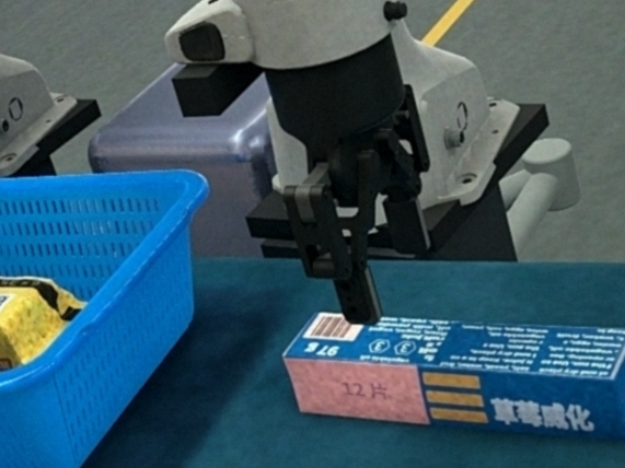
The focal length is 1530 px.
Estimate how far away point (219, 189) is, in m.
1.385
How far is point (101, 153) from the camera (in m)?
1.448
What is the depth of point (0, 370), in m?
1.095
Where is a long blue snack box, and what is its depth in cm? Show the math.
Position in the image: (512, 386)
Endpoints: (464, 427), (470, 322)
Size in pixels = √((470 - 464)² + (427 - 322)²) = 105 px
Actual size ≈ 6.4 cm
Depth = focal length · actual size / size in pixels = 1530 · 6.4 / 105 = 93.3 cm
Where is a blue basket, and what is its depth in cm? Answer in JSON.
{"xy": [44, 402], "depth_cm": 94.8}
